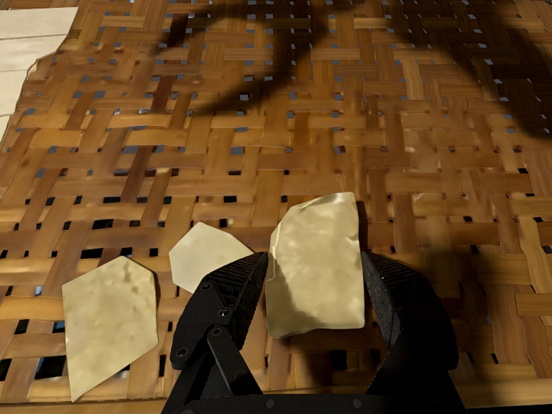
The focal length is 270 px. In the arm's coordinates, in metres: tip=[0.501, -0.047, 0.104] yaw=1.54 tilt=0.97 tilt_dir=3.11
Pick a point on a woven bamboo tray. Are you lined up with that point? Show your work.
Woven bamboo tray: pixel (415, 178)
Going straight down, the gripper lands at: (314, 265)
Error right in the image ≈ 0.097 m
Error up in the image ≈ 0.080 m
Image right, in the arm's axes = (cos(yaw), sin(yaw)) = (cos(1.54), sin(1.54)) = (0.031, 1.000)
Image up, in the arm's axes = (-sin(yaw), cos(yaw)) = (-1.000, 0.031)
Move = error right * image right + error up * image up = 0.097 * (0.031, 1.000) + 0.080 * (-1.000, 0.031) = (-0.077, 0.099) m
Target = tip + move = (0.501, -0.047) + (-0.077, 0.099) = (0.424, 0.052) m
Length of the move = sqrt((-0.077)^2 + 0.099^2) = 0.125 m
Lined up (within 0.02 m)? 0.125 >= 0.02, so no
